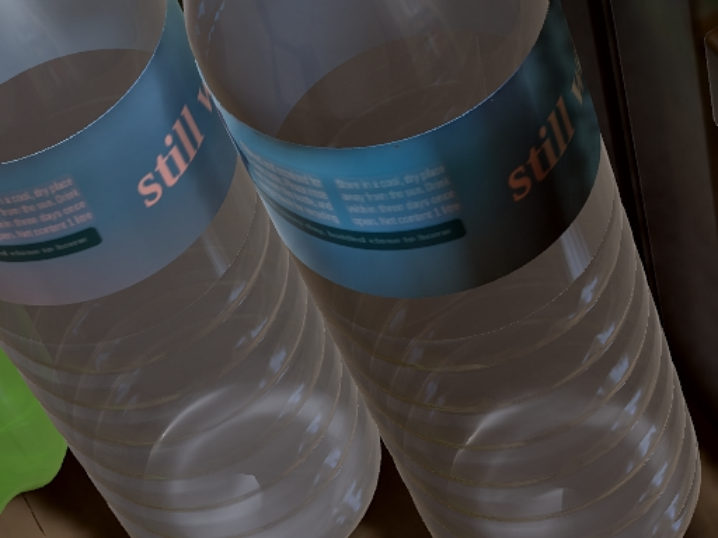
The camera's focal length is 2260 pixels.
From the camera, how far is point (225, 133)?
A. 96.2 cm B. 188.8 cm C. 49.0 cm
C. 49.0 cm
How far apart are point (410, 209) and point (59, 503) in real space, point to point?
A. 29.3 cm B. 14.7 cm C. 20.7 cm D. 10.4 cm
C. 20.7 cm
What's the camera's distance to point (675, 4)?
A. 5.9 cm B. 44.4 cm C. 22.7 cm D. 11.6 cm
B. 44.4 cm
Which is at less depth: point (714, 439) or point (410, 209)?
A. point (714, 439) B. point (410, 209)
B. point (410, 209)
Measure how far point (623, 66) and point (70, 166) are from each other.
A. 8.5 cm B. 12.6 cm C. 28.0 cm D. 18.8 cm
B. 12.6 cm
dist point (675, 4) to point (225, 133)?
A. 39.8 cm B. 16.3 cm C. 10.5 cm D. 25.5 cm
C. 10.5 cm
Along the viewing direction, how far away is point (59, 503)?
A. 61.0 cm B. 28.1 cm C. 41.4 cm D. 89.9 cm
A. 61.0 cm
